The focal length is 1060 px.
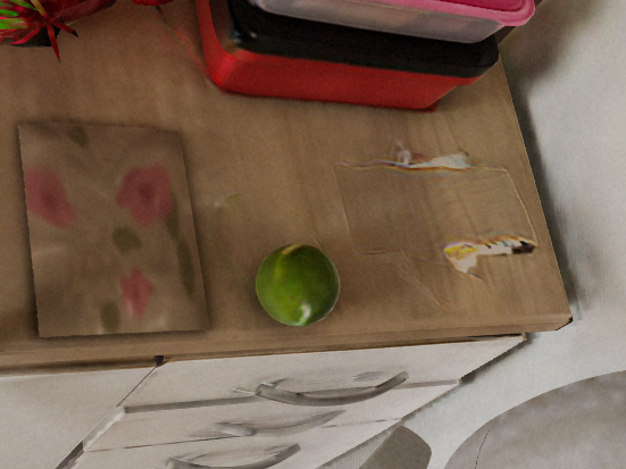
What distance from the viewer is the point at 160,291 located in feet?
2.817

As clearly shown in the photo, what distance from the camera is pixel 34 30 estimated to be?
0.788 m

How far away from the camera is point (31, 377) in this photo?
2.909 feet

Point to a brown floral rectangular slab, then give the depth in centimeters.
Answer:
(82, 184), 86.7 centimeters

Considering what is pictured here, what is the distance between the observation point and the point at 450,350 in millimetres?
1090

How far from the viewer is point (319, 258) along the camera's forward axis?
87.8 centimetres

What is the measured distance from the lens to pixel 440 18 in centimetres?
94.8

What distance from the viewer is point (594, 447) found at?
1.503ft

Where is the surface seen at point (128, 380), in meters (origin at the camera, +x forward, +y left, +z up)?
(0.949, 0.156, -0.126)

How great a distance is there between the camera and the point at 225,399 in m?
1.089
